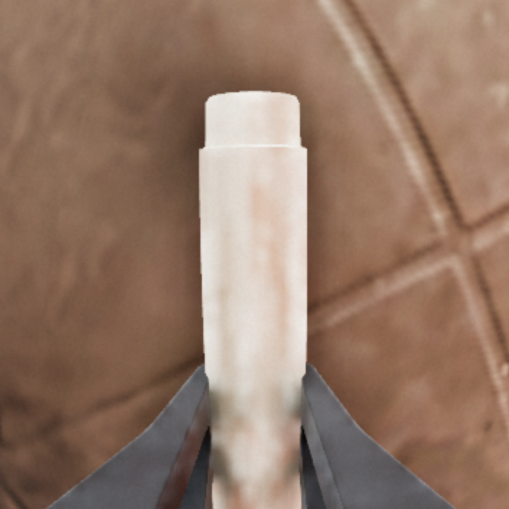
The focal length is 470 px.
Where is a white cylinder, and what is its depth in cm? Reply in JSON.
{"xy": [264, 356], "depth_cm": 9.3}
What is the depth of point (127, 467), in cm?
6.5
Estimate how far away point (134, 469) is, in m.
0.065
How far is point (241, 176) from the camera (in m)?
0.085
